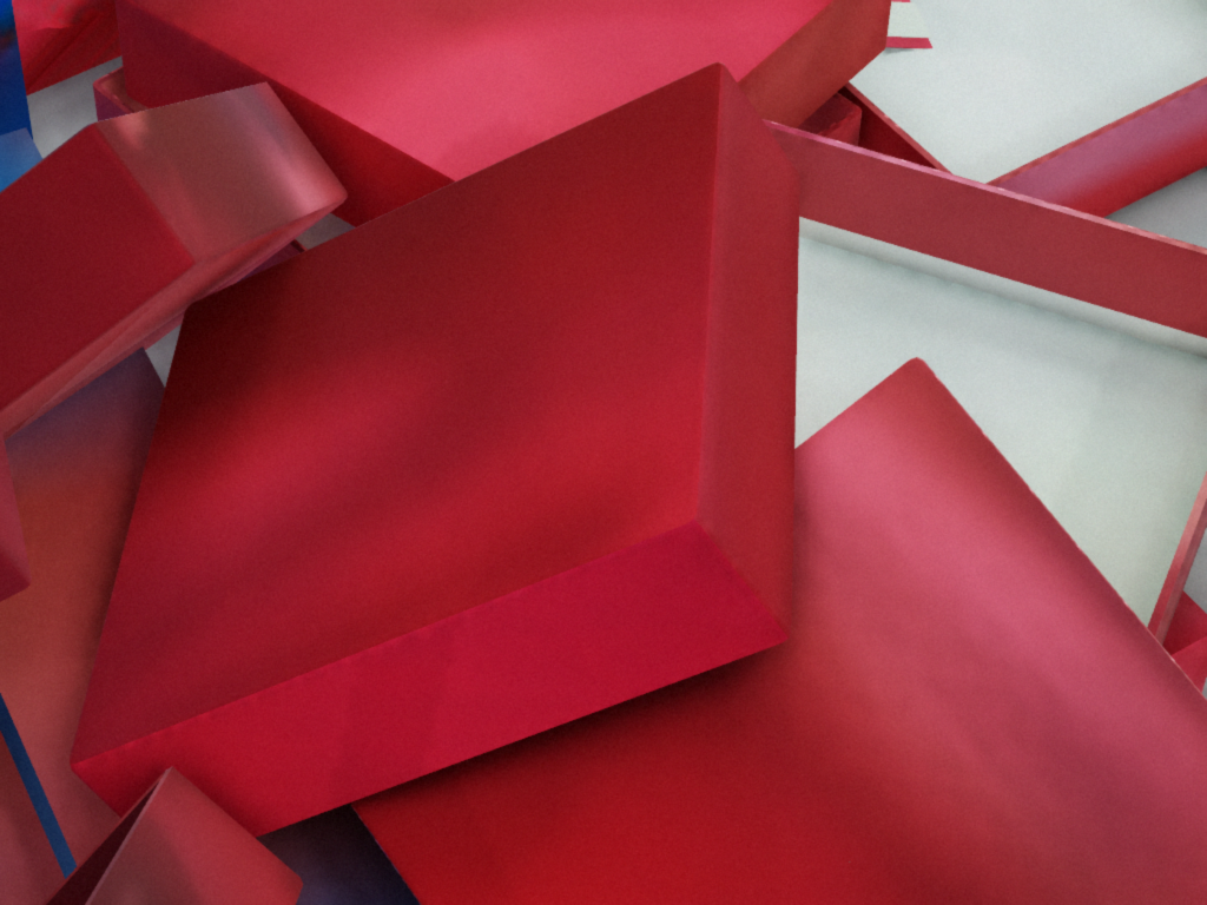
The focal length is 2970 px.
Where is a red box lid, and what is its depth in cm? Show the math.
Pixel: (374, 404)
Endpoints: (113, 587), (796, 335)
Apparent size = sqrt((796 - 113)^2 + (587 - 335)^2) = 728 px
Physical size: about 9.4 cm
Depth = focal length * physical size / apparent size = 2970 * 9.4 / 728 = 38.3 cm
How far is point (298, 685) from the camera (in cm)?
35.0
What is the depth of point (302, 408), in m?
0.390
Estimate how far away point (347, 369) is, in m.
0.391
